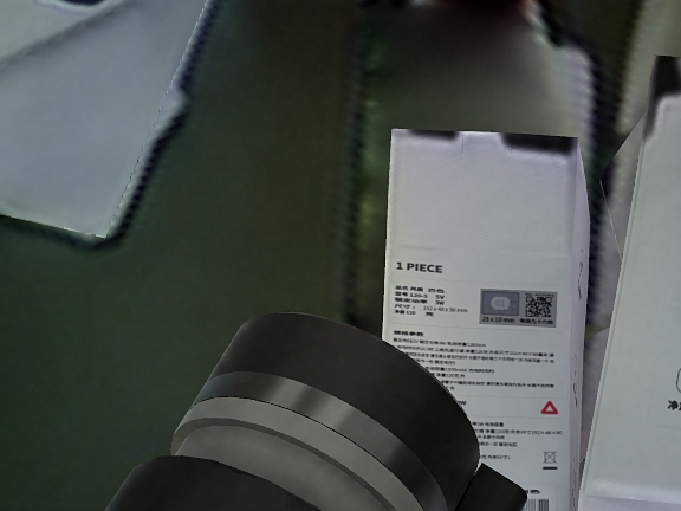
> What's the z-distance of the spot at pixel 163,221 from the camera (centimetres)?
The depth is 93.7 cm.
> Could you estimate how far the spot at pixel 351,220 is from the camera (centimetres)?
About 93.3 cm.
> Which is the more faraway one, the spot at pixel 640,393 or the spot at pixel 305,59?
the spot at pixel 305,59
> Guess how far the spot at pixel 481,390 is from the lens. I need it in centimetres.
Estimated at 82.1 cm.
